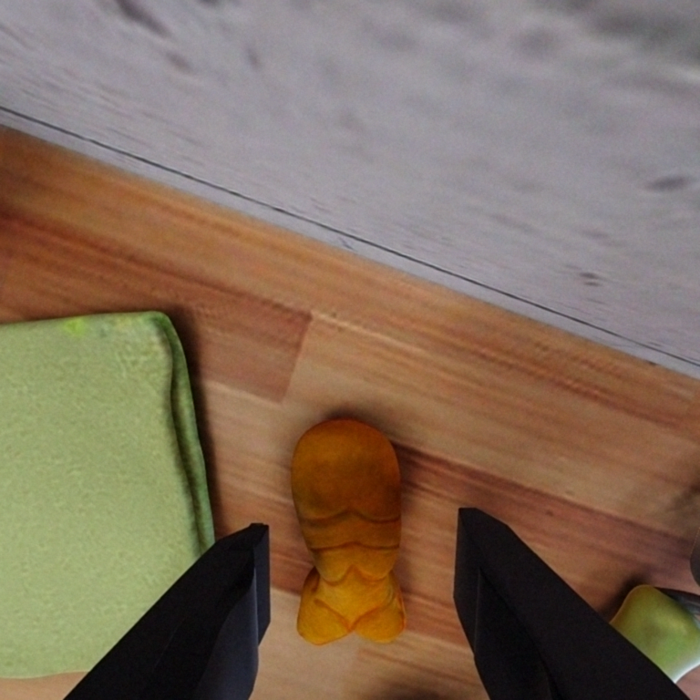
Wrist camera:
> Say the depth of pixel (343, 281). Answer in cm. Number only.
8.0
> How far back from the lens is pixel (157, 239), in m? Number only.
0.078
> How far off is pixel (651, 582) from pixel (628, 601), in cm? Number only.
1.3
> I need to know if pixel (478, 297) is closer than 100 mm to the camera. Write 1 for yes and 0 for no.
1
